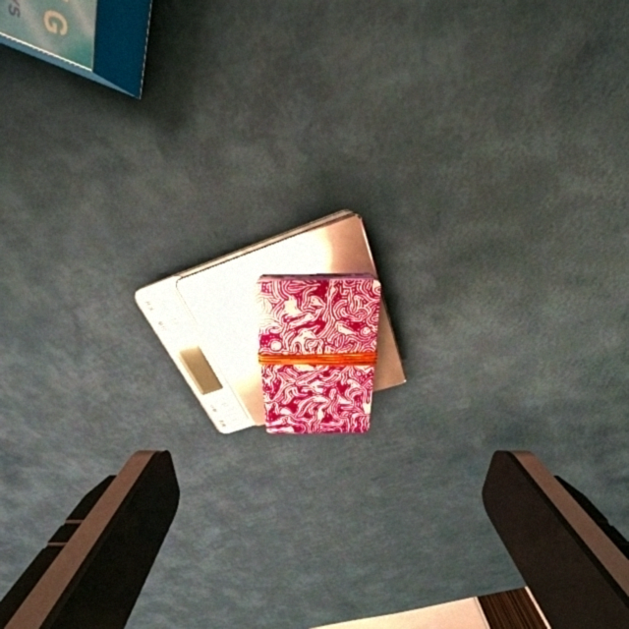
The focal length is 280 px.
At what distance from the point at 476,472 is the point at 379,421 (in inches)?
3.81

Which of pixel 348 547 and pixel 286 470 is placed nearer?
pixel 286 470

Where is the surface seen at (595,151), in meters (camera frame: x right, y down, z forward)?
(0.140, -0.081, 0.137)

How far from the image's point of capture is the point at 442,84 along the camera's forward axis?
0.415 feet

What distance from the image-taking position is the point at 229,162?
5.40 inches

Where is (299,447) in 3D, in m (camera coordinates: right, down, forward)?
(-0.011, 0.100, 0.207)

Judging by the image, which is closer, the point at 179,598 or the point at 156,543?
the point at 156,543

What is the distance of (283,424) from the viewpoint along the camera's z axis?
15.5 cm

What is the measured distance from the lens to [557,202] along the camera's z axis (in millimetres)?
146

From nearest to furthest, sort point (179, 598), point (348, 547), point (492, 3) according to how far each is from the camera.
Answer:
point (492, 3)
point (348, 547)
point (179, 598)

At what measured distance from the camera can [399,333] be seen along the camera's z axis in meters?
0.173

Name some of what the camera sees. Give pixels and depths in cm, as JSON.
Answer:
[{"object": "kitchen scale", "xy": [201, 347], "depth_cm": 15.9}]

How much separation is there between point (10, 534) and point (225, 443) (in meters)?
0.223

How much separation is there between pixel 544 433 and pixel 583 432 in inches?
1.13

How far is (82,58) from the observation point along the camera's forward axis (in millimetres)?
97

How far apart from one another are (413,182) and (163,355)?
179 millimetres

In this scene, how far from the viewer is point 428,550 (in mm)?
256

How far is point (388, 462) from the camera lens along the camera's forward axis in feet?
0.702
